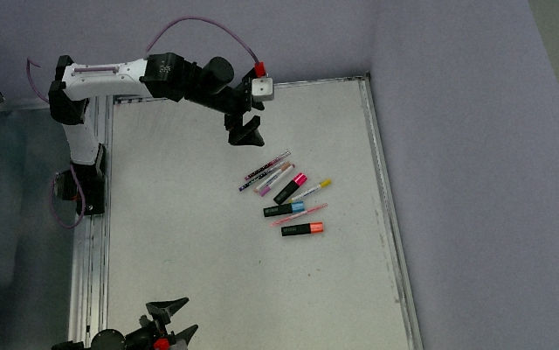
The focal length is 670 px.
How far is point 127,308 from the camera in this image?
160.8 cm

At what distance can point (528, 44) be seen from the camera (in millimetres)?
822

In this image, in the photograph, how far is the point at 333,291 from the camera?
1.610 meters

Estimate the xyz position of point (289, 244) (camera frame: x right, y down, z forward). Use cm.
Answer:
(2.5, 17.4, 167.3)

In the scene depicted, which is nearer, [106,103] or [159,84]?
[159,84]

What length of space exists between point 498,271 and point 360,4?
0.909 m

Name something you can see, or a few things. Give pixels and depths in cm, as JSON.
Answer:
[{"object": "black highlighter pen", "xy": [287, 229], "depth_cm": 167.8}]

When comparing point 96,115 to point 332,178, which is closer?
point 332,178

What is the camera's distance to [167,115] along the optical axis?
1873 millimetres

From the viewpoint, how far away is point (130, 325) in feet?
5.211

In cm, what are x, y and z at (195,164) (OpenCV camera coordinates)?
(-22.7, -2.9, 179.5)

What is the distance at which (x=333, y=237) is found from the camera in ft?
5.505

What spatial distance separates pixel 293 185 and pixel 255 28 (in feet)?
1.380

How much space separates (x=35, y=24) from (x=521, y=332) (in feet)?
4.375

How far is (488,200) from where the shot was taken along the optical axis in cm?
102.3

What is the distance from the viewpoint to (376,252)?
165.5 centimetres

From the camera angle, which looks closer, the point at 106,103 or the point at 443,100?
the point at 443,100

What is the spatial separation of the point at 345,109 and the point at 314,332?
63.5cm
